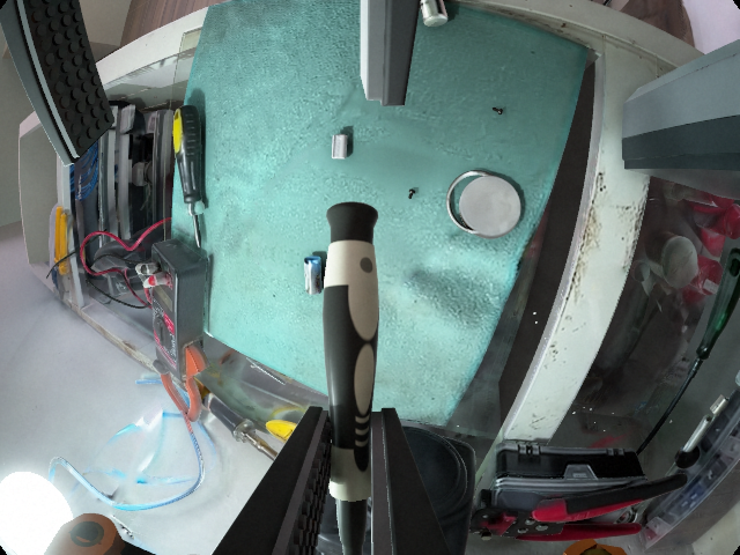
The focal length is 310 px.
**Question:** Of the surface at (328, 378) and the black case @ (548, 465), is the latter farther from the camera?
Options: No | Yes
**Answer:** Yes

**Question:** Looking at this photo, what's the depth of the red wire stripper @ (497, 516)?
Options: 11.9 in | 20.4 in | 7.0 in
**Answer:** 7.0 in

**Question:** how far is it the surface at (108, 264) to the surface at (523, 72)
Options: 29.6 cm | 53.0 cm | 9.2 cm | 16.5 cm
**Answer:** 53.0 cm

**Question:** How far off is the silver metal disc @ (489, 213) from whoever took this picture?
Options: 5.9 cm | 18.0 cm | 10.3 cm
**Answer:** 18.0 cm

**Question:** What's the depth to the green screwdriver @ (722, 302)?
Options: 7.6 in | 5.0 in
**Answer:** 5.0 in

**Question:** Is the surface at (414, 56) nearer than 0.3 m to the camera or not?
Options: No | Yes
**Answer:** Yes

